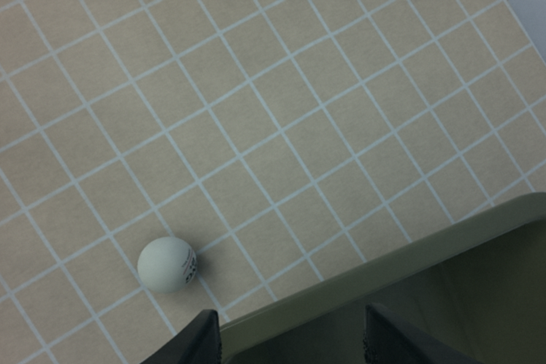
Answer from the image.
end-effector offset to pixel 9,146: Left by 20.6 cm, then up by 6.6 cm, then forward by 13.1 cm.
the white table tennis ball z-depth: 20.4 cm.
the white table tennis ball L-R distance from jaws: Left by 7.5 cm.
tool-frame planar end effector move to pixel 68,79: Left by 16.7 cm, then up by 11.7 cm.
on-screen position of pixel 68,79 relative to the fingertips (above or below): Above.
